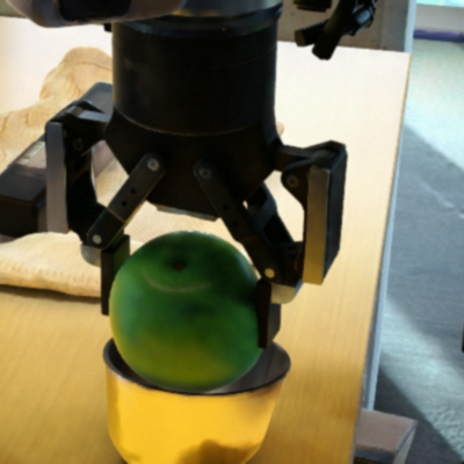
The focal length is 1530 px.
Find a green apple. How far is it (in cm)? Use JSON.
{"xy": [172, 325], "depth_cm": 71.4}
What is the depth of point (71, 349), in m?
0.89
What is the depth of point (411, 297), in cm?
259.6
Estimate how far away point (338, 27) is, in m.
0.70
